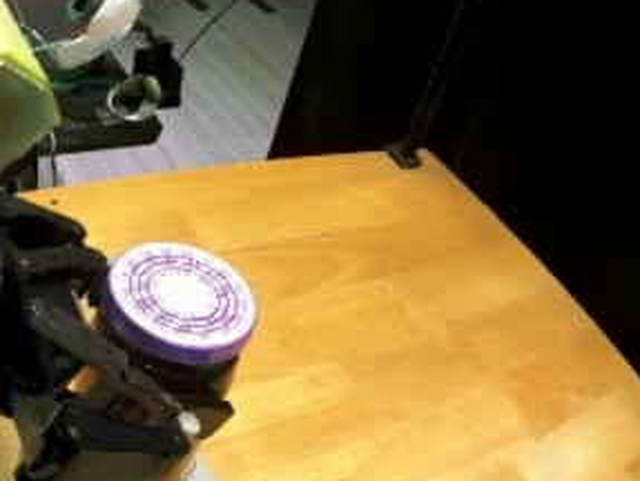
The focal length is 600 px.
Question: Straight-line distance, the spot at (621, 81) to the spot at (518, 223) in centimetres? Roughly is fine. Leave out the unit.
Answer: 26

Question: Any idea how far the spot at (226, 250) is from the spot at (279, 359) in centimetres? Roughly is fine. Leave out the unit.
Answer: 14

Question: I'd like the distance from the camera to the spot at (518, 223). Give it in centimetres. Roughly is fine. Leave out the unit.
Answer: 84

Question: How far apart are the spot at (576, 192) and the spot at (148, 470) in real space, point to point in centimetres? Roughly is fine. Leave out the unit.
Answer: 71

